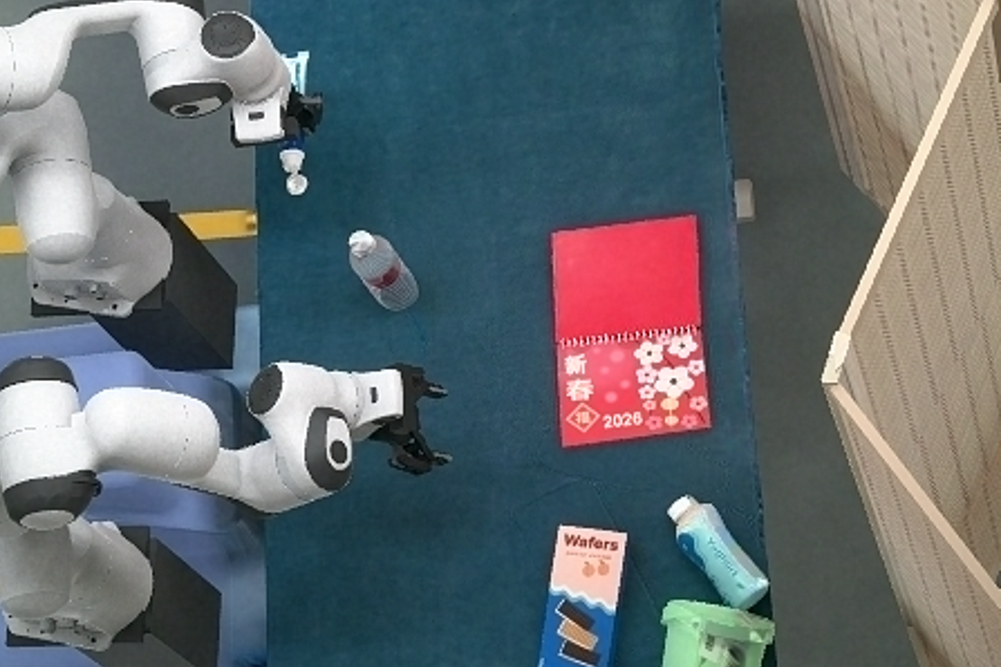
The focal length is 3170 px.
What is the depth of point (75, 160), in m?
4.363
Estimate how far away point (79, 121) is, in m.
4.402
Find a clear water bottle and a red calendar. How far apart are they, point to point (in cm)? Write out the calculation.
Clear water bottle: pixel (397, 287), depth ≈ 450.5 cm
Red calendar: pixel (637, 404), depth ≈ 444.5 cm
Offset in the image plane ≈ 37.4 cm
Depth offset = 450.5 − 444.5 = 6.0 cm
Distance = √(offset in the image plane² + depth offset²) = √(37.4² + 6.0²) = 37.9 cm
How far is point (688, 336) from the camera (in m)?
4.460
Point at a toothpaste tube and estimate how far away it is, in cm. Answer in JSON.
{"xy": [294, 148], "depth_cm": 445.9}
